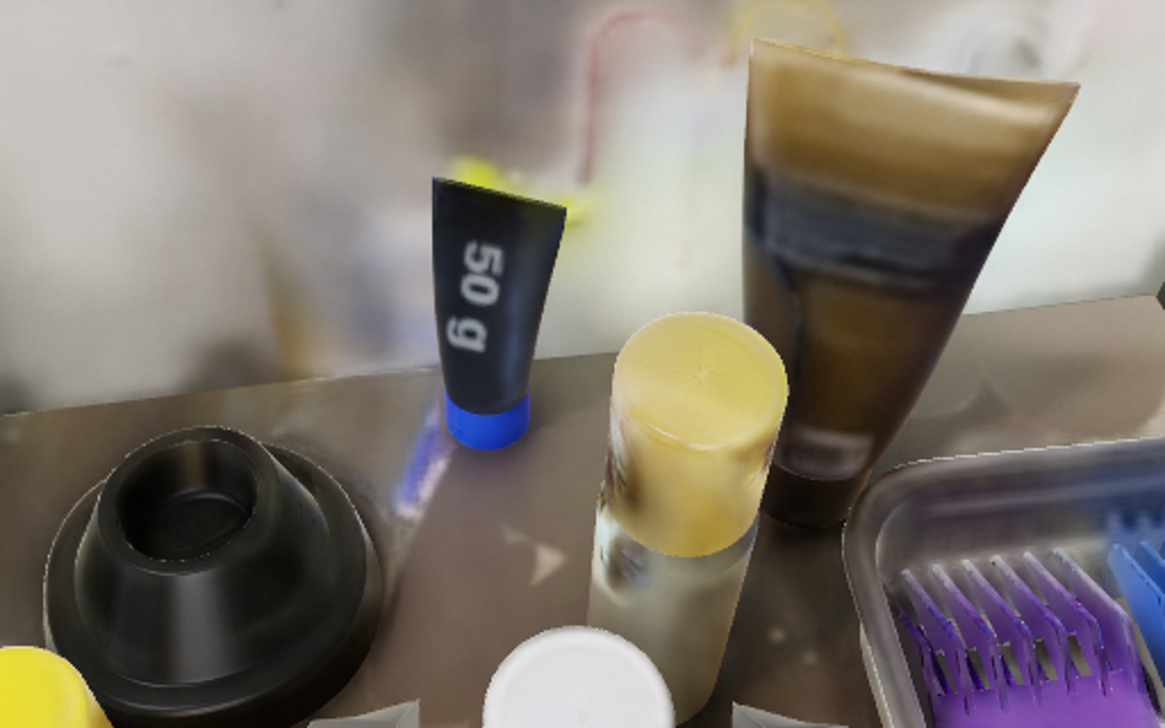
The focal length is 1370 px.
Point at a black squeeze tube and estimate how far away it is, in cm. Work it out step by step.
Position in the image: (488, 324)
Edges: (432, 290), (541, 314)
Span in the image = sqrt((541 - 432)^2 + (314 - 290)^2) = 112 px
Actual span ≈ 2.7 cm
Distance from the camera = focal length * actual span / span in the image = 1370 * 2.7 / 112 = 33.0 cm
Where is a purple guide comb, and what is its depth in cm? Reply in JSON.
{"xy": [1000, 704], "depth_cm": 29.8}
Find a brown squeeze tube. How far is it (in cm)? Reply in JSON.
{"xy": [911, 235], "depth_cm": 27.6}
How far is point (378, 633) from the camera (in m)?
0.333
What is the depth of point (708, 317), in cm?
24.3
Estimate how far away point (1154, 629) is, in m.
0.321
